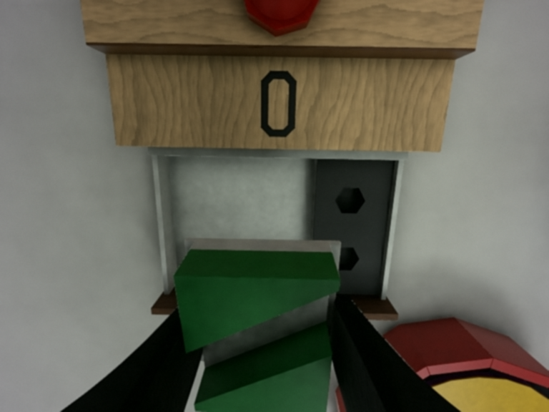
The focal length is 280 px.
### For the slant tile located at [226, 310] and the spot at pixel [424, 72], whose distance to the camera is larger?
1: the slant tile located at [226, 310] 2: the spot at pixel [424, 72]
2

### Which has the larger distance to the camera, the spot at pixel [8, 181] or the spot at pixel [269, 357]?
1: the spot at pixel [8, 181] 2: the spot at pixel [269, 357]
1

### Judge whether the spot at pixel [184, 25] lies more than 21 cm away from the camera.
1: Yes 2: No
2

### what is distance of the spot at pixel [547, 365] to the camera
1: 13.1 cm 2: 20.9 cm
2

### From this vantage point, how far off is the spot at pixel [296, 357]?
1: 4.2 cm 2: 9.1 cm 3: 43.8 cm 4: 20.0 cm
2

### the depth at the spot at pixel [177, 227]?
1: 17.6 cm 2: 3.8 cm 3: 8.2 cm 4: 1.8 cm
1

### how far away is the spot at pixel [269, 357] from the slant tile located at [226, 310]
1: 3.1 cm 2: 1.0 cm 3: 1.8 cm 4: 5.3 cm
1

